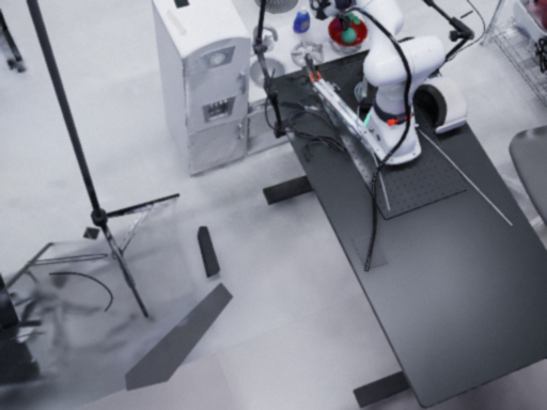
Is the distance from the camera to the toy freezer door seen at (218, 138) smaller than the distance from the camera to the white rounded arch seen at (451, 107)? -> Nope.
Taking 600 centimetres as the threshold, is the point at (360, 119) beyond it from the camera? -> Nope.
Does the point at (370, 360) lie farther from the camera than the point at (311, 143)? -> Yep.
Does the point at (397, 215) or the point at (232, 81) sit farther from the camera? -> The point at (232, 81).
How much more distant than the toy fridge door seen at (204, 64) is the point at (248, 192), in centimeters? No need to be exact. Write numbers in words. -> Sixty-three centimetres.
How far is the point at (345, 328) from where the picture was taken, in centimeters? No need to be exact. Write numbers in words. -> Three hundred nineteen centimetres.
